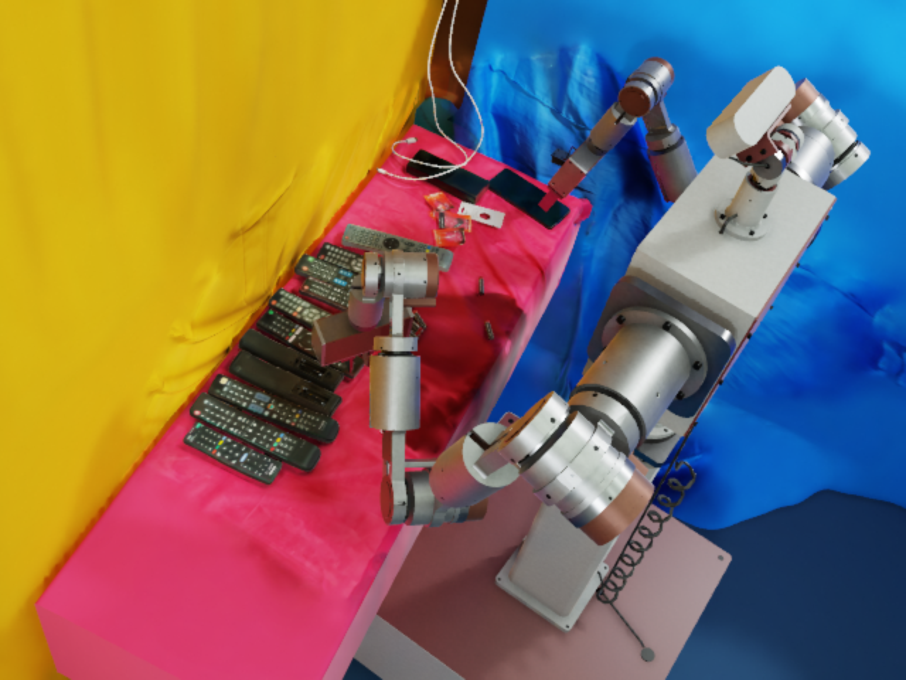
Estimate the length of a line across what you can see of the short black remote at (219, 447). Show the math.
Actual size ≈ 16.3 cm
Edges: (187, 432), (277, 475)
Apparent size = √((277 − 187)² + (475 − 432)²) = 100 px
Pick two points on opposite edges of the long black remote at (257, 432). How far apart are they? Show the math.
Actual size ≈ 22.4 cm
Edges: (195, 402), (317, 462)
Apparent size = √((317 − 195)² + (462 − 402)²) = 136 px
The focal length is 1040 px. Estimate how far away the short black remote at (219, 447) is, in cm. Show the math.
Distance = focal length × actual size / apparent size = 1040 × 16.3 / 100 = 169.5 cm
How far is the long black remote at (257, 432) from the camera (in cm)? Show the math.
Distance = focal length × actual size / apparent size = 1040 × 22.4 / 136 = 171.3 cm
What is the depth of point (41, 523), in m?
1.438
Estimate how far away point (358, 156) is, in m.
2.082
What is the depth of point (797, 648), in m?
2.452
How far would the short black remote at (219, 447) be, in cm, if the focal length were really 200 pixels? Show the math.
Distance = focal length × actual size / apparent size = 200 × 16.3 / 100 = 32.6 cm
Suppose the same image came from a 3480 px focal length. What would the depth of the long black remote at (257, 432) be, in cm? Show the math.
Distance = focal length × actual size / apparent size = 3480 × 22.4 / 136 = 573.2 cm
